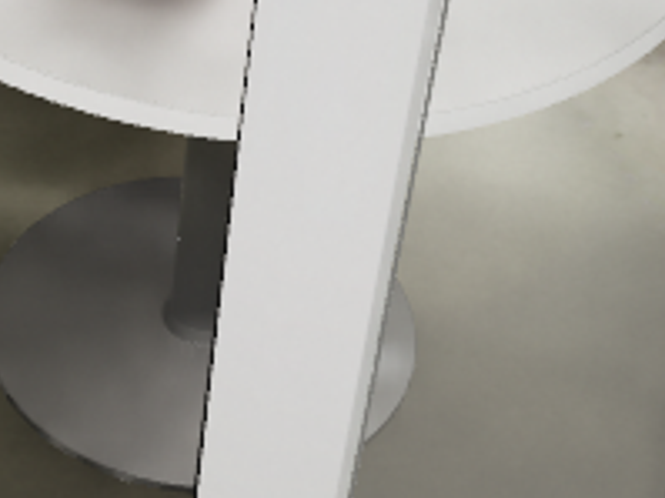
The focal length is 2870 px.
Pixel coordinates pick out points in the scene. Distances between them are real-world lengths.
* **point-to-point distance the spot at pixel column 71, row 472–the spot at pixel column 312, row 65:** 183 cm
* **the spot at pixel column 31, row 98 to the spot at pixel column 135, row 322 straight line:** 41 cm
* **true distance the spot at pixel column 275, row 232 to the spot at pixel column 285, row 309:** 5 cm
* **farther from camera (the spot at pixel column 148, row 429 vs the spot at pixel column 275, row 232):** the spot at pixel column 148, row 429
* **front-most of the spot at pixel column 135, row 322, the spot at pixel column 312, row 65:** the spot at pixel column 312, row 65
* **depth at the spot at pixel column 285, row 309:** 134 cm
